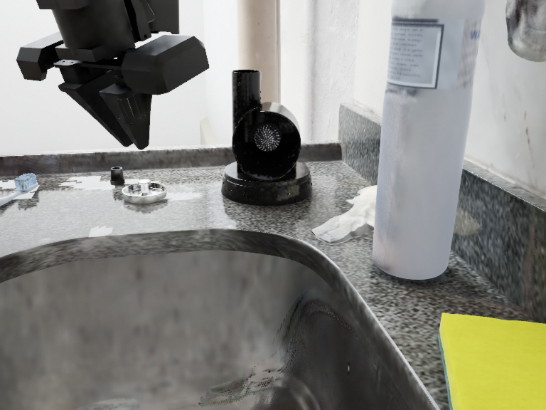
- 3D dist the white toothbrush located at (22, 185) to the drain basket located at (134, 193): 0.112 meters.
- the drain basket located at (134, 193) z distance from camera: 0.533 meters.
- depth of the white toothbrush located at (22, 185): 0.533 meters.
